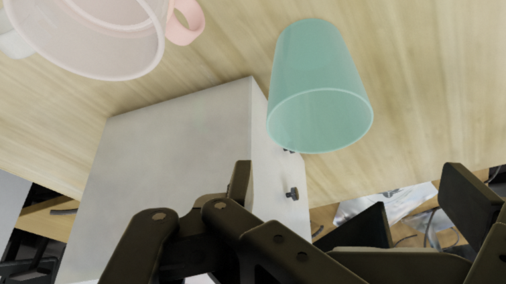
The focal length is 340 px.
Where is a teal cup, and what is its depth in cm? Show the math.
Location: (336, 103)
Edge pixels: (284, 29), (331, 151)
Span in the image = √((331 - 284)² + (151 - 29)²) = 131 px
True span ≈ 10.1 cm
Depth = focal length × true span / span in the image = 340 × 10.1 / 131 = 26.2 cm
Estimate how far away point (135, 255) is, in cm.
8.7
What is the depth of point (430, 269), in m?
0.09
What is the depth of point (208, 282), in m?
0.27
